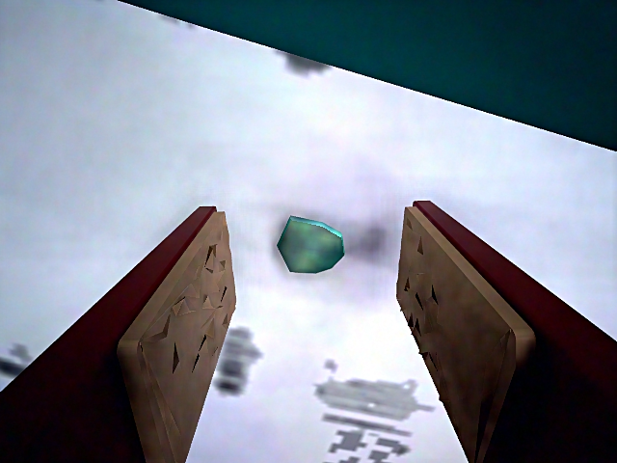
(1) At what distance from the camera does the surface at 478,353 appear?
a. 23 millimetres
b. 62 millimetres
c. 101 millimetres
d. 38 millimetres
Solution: d
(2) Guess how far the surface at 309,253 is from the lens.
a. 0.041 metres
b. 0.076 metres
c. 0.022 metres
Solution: b
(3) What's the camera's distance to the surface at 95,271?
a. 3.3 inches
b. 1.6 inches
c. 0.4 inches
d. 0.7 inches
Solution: a
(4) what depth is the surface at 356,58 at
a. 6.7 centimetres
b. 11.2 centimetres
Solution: a
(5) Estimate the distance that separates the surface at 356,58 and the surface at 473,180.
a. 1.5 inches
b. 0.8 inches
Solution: a
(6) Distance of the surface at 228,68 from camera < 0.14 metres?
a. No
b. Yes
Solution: b
